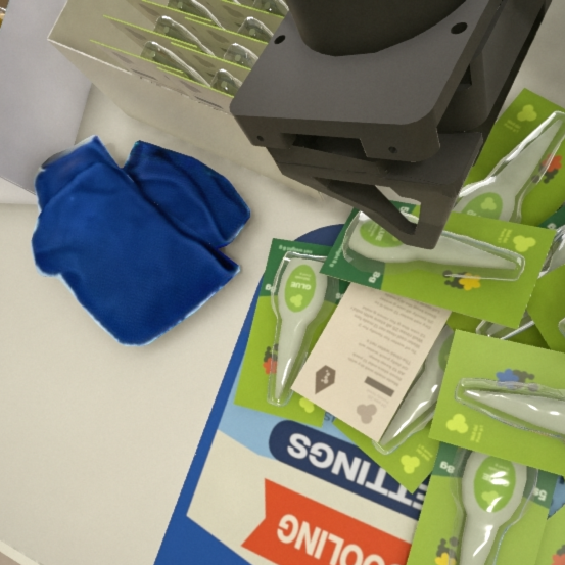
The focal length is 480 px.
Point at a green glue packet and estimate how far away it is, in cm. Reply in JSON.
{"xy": [518, 384], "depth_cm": 24.0}
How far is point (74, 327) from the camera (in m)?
0.364
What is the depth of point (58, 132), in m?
0.371
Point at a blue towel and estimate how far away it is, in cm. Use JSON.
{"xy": [176, 207], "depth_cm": 31.3}
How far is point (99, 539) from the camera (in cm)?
33.3
